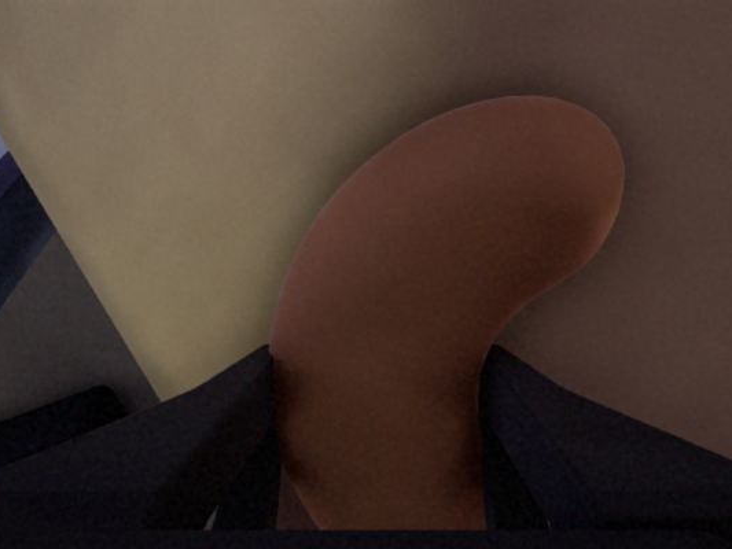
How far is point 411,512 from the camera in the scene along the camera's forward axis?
0.161m

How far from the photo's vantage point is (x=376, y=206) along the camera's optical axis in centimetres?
13.9

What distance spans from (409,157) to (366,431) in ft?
0.138

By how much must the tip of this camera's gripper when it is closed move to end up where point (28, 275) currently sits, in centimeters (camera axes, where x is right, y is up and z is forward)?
(-27.0, 1.6, 65.4)

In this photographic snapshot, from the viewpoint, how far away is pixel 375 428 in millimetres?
153

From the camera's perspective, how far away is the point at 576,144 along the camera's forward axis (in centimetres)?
13.5

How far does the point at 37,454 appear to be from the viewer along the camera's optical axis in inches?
4.07

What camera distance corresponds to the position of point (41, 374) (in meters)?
0.866

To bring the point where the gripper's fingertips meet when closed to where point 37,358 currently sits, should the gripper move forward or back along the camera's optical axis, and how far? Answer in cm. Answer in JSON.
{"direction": "forward", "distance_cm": 69.1}

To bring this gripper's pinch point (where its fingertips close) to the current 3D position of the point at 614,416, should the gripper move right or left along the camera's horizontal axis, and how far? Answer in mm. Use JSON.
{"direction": "right", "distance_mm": 26}

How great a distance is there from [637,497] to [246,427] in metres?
0.057

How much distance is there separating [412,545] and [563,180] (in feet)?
0.213

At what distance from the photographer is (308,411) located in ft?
0.502

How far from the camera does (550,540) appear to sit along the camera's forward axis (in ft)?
0.282

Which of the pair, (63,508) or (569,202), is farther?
(569,202)

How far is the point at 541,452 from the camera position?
4.44 inches

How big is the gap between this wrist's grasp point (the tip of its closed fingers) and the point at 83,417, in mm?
700

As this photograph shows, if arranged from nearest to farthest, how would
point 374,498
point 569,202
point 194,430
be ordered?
point 194,430 → point 569,202 → point 374,498

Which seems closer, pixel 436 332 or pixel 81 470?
pixel 81 470

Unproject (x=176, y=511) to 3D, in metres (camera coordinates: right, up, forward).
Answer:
(-0.018, -0.022, 0.098)

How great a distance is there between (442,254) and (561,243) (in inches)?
0.64

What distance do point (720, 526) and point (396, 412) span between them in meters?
0.069

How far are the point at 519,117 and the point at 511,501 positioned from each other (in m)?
0.056

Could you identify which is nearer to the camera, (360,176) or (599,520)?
(599,520)

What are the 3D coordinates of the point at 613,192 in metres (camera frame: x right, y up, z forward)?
(0.034, 0.011, 0.140)

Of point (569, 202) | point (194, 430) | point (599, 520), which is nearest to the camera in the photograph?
point (599, 520)

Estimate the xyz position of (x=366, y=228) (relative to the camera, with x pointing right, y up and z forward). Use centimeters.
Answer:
(0.0, 0.6, 14.0)
